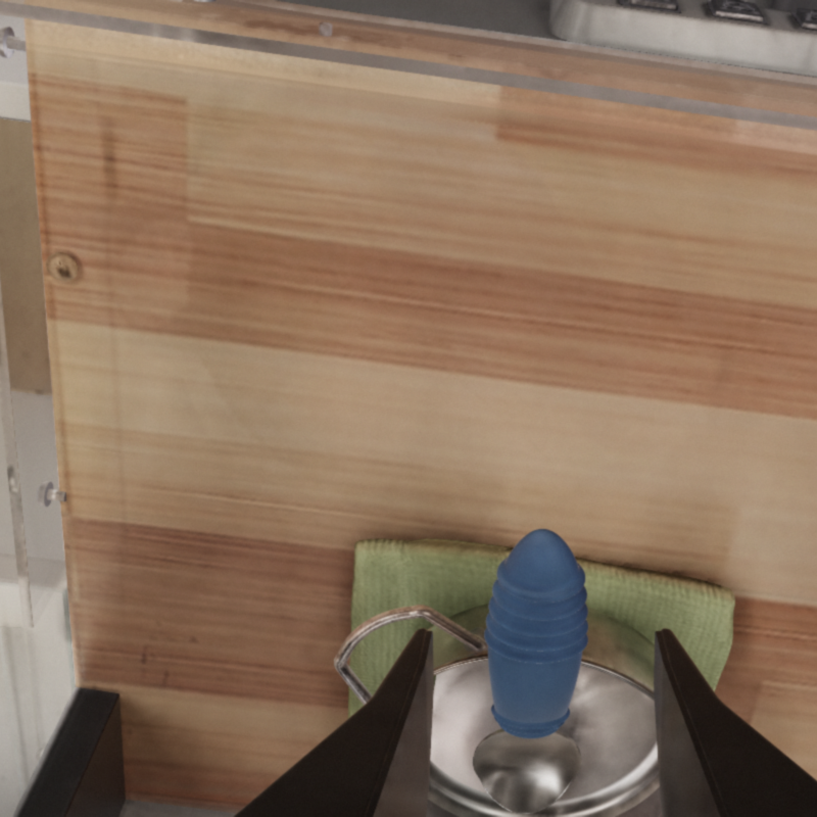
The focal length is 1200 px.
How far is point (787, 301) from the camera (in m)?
0.293
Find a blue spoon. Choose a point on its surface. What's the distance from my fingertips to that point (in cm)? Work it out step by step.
Where the fingertips would meet: at (543, 659), depth: about 21.6 cm
Blue spoon: at (528, 703), depth: about 29.6 cm
Ahead = object depth - fingertip depth = 29.6 - 21.6 = 8.0 cm
Right of the fingertips: about -0.3 cm
Down from the fingertips: about 2.7 cm
Total distance = sqrt(ahead^2 + right^2 + down^2) = sqrt(8.0^2 + (-0.3)^2 + 2.7^2) = 8.4 cm
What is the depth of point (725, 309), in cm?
29.4
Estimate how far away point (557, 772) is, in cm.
36.1
